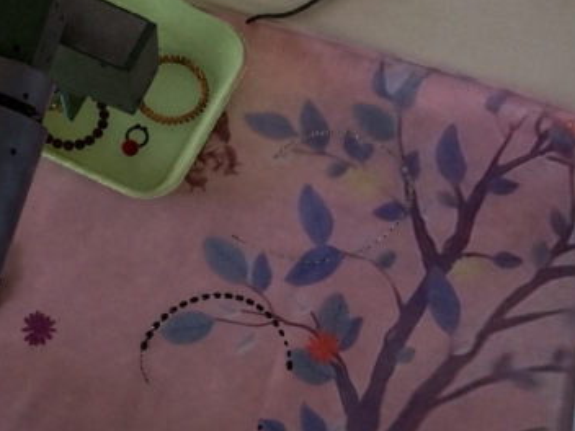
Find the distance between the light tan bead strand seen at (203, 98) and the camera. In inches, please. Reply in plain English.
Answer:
The camera is separated from the light tan bead strand seen at (203, 98) by 35.7 in.
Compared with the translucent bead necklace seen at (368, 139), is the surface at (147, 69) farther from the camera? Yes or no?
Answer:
No
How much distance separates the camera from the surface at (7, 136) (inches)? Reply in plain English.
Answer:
The distance from the camera to the surface at (7, 136) comes out to 21.4 in.
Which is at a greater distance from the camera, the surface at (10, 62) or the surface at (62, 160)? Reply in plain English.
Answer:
As for the surface at (10, 62) and the surface at (62, 160), the farther away is the surface at (62, 160).
